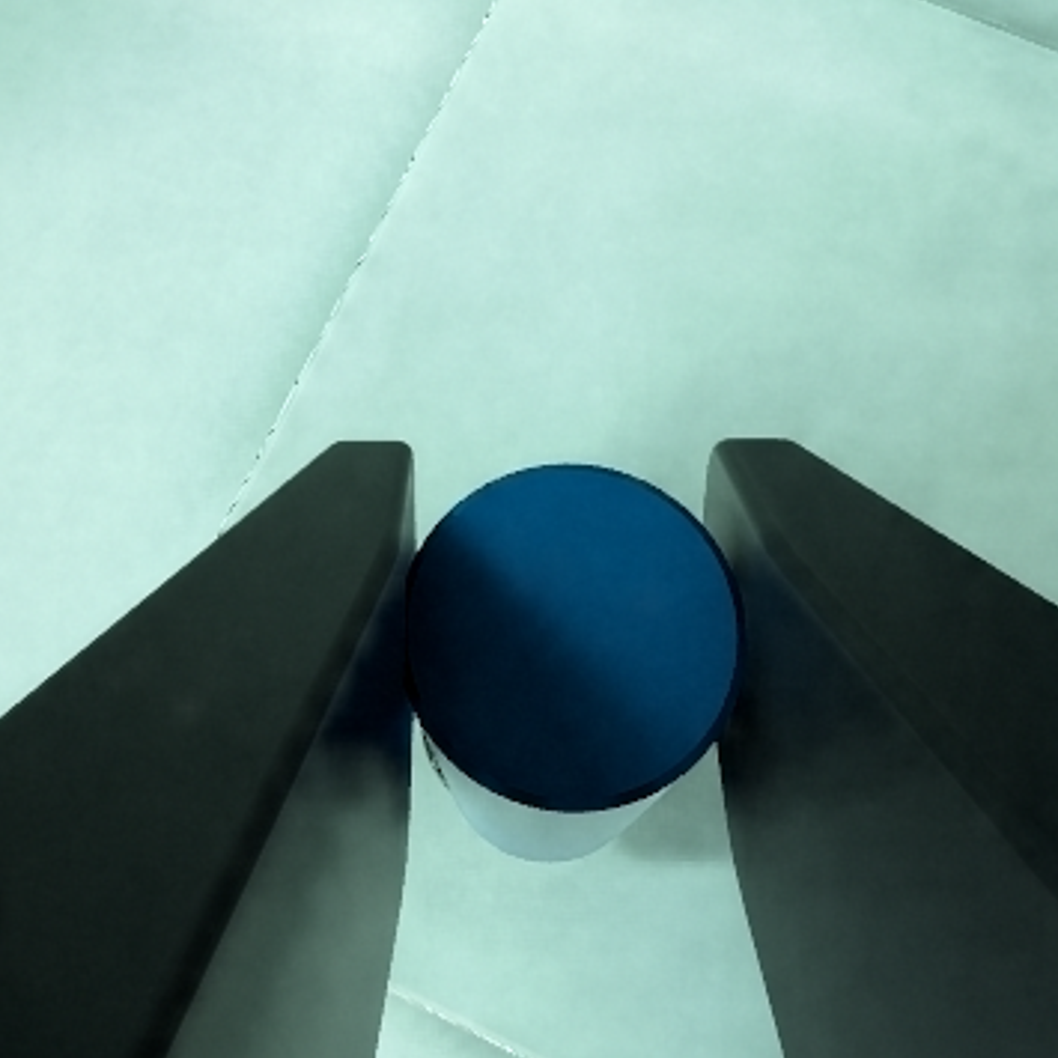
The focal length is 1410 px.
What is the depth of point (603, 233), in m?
0.134
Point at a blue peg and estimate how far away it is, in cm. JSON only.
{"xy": [558, 716], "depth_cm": 6.2}
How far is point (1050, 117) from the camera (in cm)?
13.8
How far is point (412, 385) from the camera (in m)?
0.129
